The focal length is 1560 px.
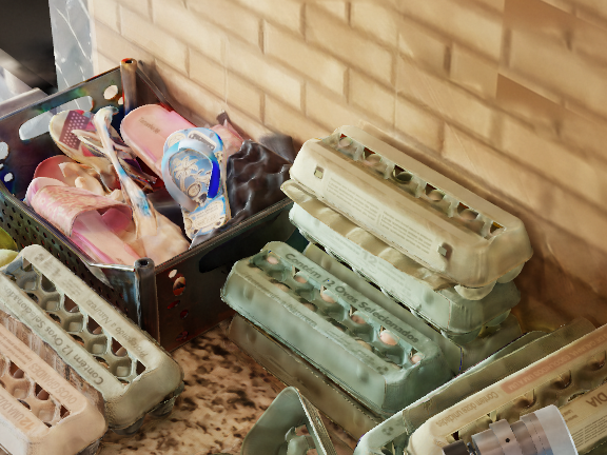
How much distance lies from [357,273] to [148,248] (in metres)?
0.305

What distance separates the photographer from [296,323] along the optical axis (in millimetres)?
1778

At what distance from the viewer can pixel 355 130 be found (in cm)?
185.1

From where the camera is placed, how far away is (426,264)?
169.9 cm

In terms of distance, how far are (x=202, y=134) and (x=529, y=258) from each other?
532 millimetres

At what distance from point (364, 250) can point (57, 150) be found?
577 mm

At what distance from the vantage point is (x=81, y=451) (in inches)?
68.74

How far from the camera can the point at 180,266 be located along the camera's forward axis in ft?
6.111

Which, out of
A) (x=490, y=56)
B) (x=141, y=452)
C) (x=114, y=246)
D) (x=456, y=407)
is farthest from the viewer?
(x=114, y=246)

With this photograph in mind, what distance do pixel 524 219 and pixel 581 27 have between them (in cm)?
26.4

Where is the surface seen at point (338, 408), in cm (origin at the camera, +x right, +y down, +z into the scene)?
(4.0, 20.5, 177.5)

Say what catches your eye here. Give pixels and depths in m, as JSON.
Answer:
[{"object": "beige egg carton", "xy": [39, 362], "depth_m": 1.798}, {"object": "pink slide sandal", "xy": [102, 248], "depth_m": 1.962}]

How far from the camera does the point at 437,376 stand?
1729 mm

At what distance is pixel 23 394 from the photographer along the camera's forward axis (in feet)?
5.866

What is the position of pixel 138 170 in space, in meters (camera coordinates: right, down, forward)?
(-0.224, -0.078, 2.118)

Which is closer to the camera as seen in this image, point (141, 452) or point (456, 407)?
point (456, 407)

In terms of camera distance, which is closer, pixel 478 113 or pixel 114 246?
pixel 478 113

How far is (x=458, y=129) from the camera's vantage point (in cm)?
174.6
